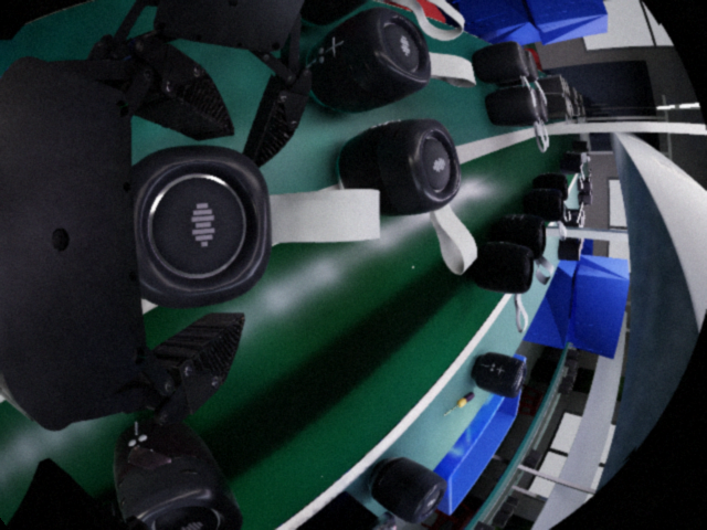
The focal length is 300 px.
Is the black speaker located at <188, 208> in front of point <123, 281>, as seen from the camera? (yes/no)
No
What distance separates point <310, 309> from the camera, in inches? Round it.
16 inches
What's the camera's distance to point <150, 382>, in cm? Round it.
9 centimeters
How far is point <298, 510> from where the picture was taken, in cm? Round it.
41 centimeters
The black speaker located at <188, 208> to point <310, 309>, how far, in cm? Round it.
26 centimeters
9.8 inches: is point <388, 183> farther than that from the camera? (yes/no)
Yes
